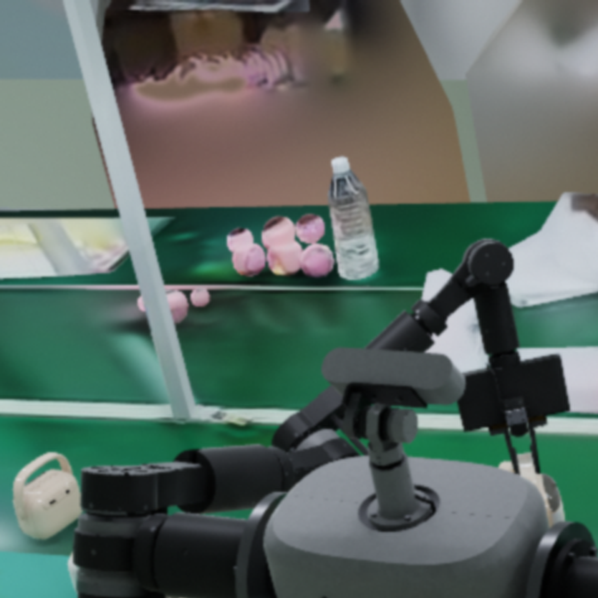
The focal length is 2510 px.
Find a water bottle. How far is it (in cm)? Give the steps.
Position in the image: (347, 245)
Opposite edges: (342, 157), (360, 278)
Size in the image = √((360 − 342)² + (278 − 157)²) = 122 px
True size ≈ 22.6 cm
Depth = focal length × true size / size in the image = 2510 × 22.6 / 122 = 465.0 cm
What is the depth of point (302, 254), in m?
4.516
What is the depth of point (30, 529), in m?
3.987
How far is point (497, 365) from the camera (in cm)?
335.6
